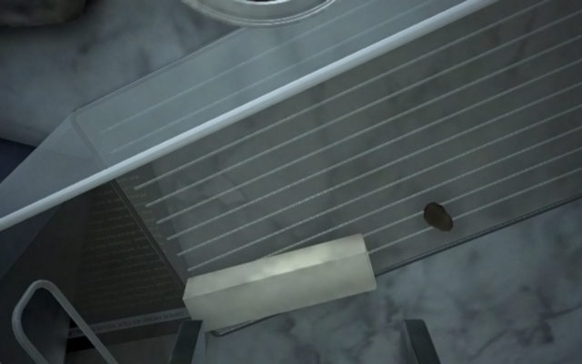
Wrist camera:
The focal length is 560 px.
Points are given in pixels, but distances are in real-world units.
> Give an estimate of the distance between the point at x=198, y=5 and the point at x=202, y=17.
About 2.5 inches
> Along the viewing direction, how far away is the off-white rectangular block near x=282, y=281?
About 10.9 inches
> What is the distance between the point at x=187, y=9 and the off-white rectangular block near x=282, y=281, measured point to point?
About 5.3 inches
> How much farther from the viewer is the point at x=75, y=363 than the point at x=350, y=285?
About 1.9 inches
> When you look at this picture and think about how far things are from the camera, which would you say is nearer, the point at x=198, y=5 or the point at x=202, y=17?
The point at x=198, y=5
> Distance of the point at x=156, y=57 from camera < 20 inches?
Yes
